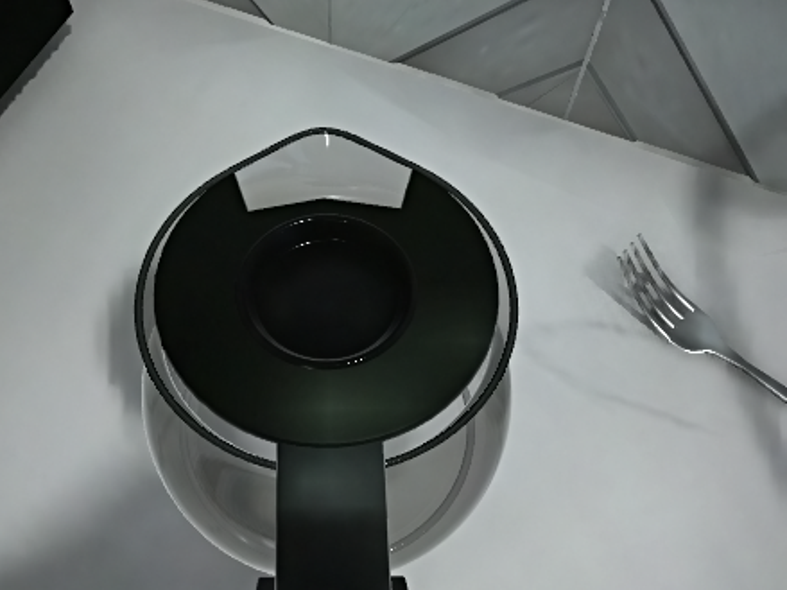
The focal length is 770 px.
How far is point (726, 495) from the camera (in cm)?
34.0
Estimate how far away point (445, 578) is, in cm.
32.5
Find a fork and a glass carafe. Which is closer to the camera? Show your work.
Fork: pixel (696, 327), depth ≈ 37.6 cm
Glass carafe: pixel (284, 303), depth ≈ 20.2 cm
Comparison: 20.2 < 37.6
Answer: glass carafe
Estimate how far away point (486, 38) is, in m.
0.421
